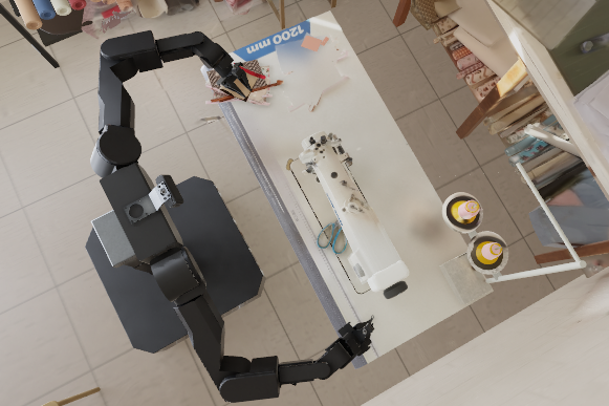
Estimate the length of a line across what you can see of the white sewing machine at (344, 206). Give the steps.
Real size ≈ 52.0 cm
Endpoints: (307, 137), (387, 287)
Apparent size = √((387 - 307)² + (287 - 137)²) = 170 px
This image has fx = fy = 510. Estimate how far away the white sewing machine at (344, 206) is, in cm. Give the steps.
Distance from the camera = focal length · real size / apparent size = 510 · 52.0 / 170 = 156.0 cm
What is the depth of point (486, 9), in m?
2.421
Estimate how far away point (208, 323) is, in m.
1.420
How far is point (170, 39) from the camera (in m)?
1.646
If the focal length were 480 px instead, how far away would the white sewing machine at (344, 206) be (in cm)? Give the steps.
Distance from the camera = focal length · real size / apparent size = 480 · 52.0 / 170 = 146.8 cm
